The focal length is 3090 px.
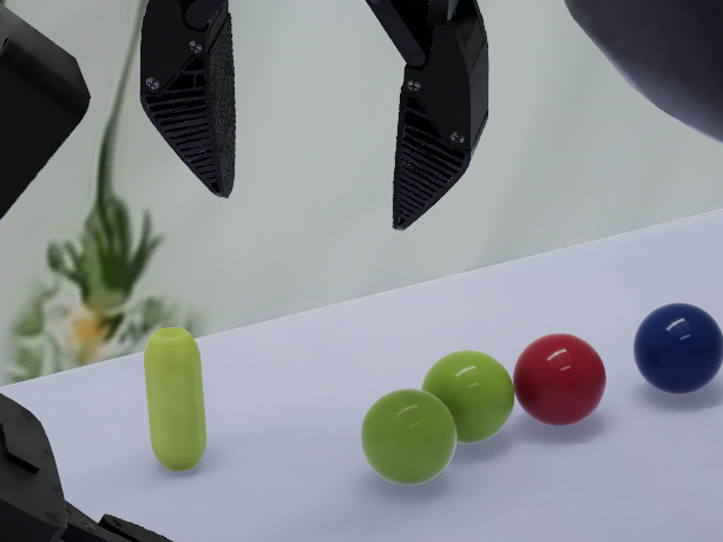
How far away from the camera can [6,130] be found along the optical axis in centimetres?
79.6

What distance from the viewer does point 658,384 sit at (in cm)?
116.2

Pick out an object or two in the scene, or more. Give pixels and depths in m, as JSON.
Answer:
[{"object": "red ball", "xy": [557, 387], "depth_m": 1.132}, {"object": "green ball", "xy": [394, 443], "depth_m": 1.093}, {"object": "yellow green cylinder", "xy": [179, 442], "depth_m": 1.125}]

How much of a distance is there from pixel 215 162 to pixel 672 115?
504mm

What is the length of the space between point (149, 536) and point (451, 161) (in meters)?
0.219

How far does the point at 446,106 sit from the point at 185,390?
15.0 centimetres

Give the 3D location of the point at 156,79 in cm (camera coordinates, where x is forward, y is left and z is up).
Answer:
(108.0, 7.1, 6.7)

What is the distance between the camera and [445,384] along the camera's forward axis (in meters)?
1.125

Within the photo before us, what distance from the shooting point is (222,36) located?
3.543ft

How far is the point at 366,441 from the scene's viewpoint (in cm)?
110.2

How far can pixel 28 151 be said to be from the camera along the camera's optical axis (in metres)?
0.799

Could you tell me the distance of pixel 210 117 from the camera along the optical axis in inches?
42.69

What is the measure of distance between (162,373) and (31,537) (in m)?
0.294

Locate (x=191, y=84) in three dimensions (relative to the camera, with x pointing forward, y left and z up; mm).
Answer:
(1080, 59, 65)

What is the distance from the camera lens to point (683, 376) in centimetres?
115.5
